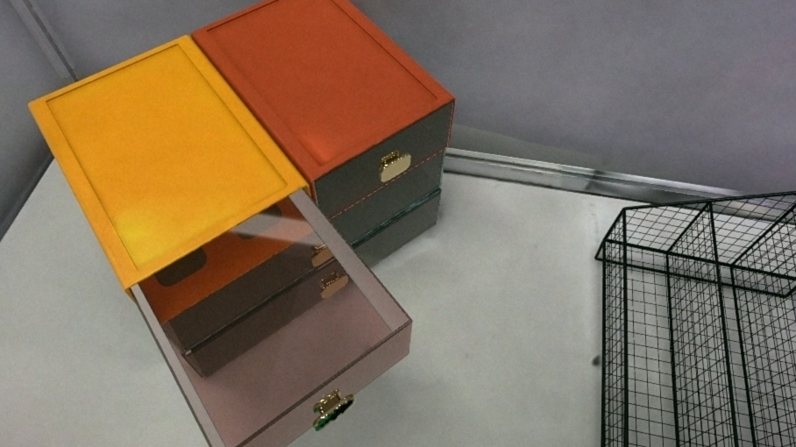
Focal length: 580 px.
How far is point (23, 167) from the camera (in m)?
0.822
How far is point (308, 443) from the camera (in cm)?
59.1
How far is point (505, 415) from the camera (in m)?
0.608
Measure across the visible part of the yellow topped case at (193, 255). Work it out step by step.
Real span ≈ 16.6 cm
Edge pixels: (126, 292), (310, 192)
Span in the image = √((310 - 126)² + (292 - 192)²) = 209 px
